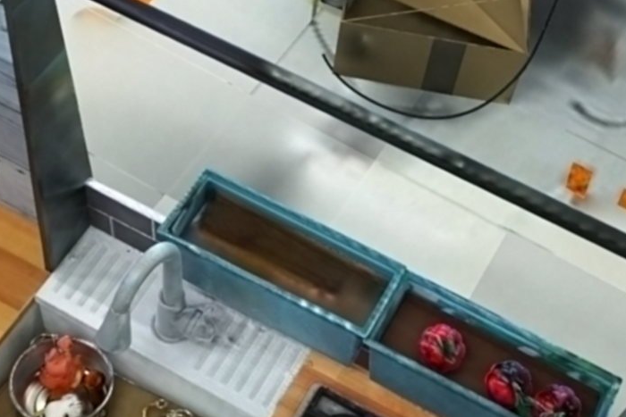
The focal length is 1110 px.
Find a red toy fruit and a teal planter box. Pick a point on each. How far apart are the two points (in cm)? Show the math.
Red toy fruit: at (437, 346), depth ≈ 118.1 cm
Teal planter box: at (232, 253), depth ≈ 126.4 cm
Difference in the image plane ≈ 24.4 cm
Depth difference = 126.4 - 118.1 = 8.3 cm
Total distance = sqrt(difference in the image plane^2 + depth difference^2) = sqrt(24.4^2 + 8.3^2) = 25.8 cm
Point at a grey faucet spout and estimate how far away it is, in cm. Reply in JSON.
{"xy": [118, 312], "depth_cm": 115.0}
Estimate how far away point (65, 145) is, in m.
1.241
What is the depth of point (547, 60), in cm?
245.6
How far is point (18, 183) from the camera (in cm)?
135.1
